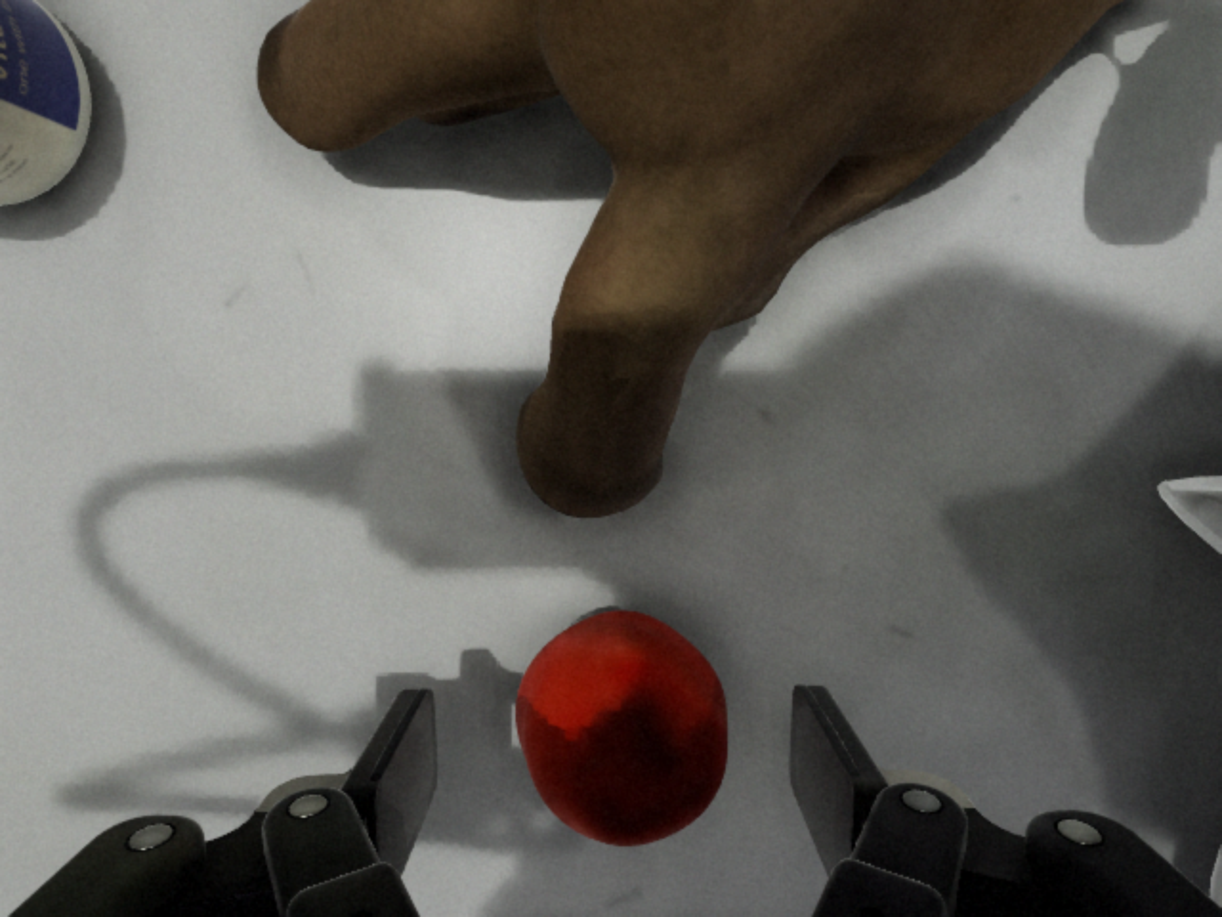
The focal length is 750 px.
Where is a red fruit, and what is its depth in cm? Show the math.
Position in the image: (619, 734)
Edges: (588, 617), (662, 838)
Apparent span = √((662 - 588)² + (838 - 617)²) = 233 px
Real span ≈ 4.5 cm
Distance = focal length × real span / apparent span = 750 × 4.5 / 233 = 14.5 cm
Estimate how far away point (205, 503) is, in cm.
17.7
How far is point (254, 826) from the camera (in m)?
0.108
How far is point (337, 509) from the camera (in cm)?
17.7
